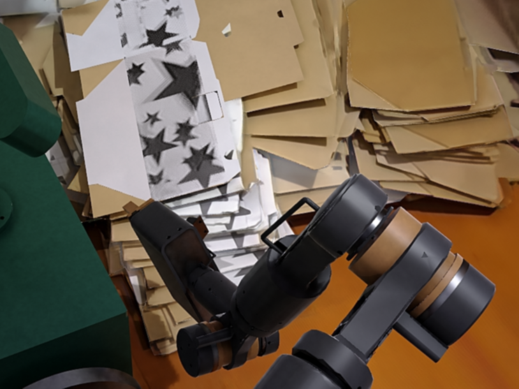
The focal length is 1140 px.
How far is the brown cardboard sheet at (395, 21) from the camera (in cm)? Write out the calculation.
Actual span: about 17.1 cm
Endpoints: (348, 30), (457, 10)
Span in the image = sqrt((457 - 348)^2 + (30 - 10)^2) = 111 px
Distance from the camera = focal length * actual span / span in the image = 1140 * 17.1 / 111 = 175.6 cm
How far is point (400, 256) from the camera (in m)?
0.883
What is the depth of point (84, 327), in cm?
94.7
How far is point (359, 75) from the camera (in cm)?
167.3
